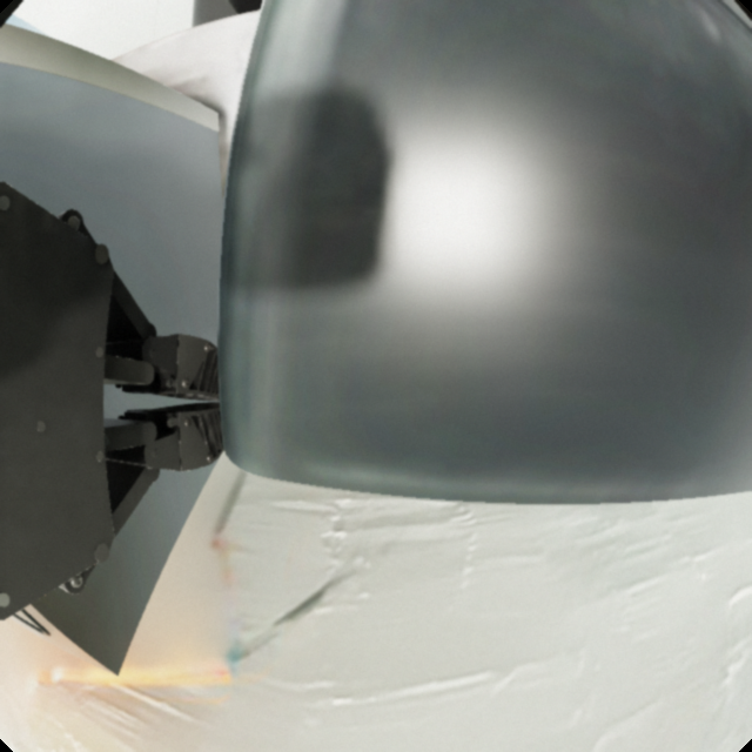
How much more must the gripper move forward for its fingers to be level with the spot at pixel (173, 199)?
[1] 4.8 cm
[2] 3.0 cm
[2]
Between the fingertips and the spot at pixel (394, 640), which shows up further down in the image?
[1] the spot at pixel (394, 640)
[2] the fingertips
[1]
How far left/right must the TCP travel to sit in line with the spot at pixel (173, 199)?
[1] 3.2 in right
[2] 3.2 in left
[2]
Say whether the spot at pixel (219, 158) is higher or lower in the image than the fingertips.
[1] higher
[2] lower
[1]
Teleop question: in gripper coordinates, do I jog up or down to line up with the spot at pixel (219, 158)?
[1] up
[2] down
[1]
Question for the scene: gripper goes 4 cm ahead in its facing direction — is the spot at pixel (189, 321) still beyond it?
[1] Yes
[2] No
[1]
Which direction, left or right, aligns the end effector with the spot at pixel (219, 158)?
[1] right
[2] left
[2]
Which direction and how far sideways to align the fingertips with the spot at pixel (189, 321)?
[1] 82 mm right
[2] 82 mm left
[2]
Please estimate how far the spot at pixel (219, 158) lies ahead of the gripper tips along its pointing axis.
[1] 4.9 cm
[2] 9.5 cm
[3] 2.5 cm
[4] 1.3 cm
[2]
